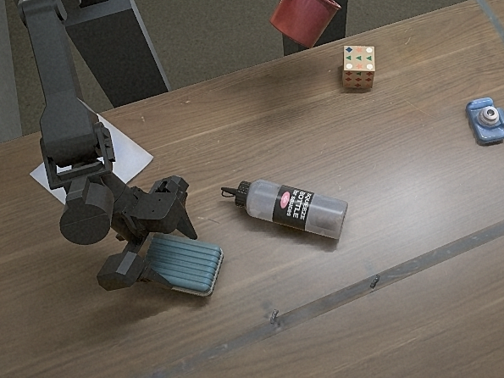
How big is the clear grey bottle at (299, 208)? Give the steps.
Physical size ≈ 16.3 cm
Opposite edges: (245, 194), (344, 221)
Apparent size = √((344 − 245)² + (221 − 194)²) = 103 px
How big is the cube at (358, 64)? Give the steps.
Physical size ≈ 7.9 cm
Opposite edges: (358, 45), (358, 87)
Apparent size = 87 − 45 = 42 px
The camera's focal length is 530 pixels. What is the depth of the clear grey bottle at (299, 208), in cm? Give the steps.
Distance from the camera = focal length × physical size ÷ apparent size = 530 × 16.3 ÷ 103 = 83.9 cm
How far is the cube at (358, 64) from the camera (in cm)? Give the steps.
Distance from the camera = focal length × physical size ÷ apparent size = 530 × 7.9 ÷ 42 = 99.7 cm
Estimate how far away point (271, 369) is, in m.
0.780
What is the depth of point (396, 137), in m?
0.969
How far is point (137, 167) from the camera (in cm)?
92.9
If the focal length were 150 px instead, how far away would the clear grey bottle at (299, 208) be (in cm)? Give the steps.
Distance from the camera = focal length × physical size ÷ apparent size = 150 × 16.3 ÷ 103 = 23.7 cm
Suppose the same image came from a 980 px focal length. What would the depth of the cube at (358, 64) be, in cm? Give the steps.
Distance from the camera = focal length × physical size ÷ apparent size = 980 × 7.9 ÷ 42 = 184.3 cm
